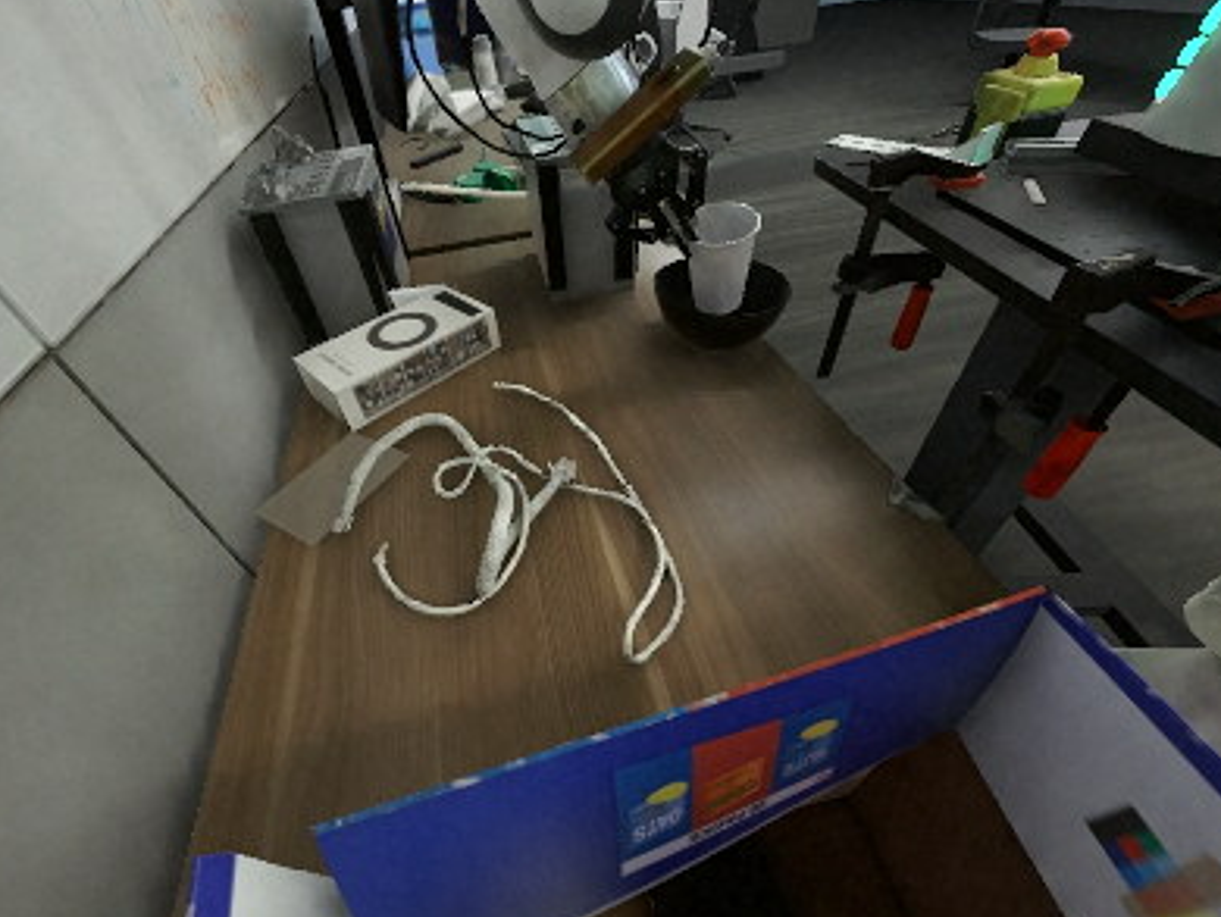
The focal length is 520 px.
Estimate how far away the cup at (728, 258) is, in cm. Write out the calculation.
Actual size ≈ 7.1 cm
Edges: (689, 258), (751, 258)
Apparent size = 751 − 689 = 62 px
Depth = focal length × actual size ÷ apparent size = 520 × 7.1 ÷ 62 = 59.5 cm
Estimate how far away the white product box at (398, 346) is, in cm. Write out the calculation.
Actual size ≈ 24.0 cm
Edges: (313, 396), (477, 300)
Apparent size = √((477 − 313)² + (396 − 300)²) = 190 px
Depth = focal length × actual size ÷ apparent size = 520 × 24.0 ÷ 190 = 65.7 cm
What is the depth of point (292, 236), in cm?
63.6
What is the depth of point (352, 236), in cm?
64.7
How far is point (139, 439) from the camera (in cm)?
40.8
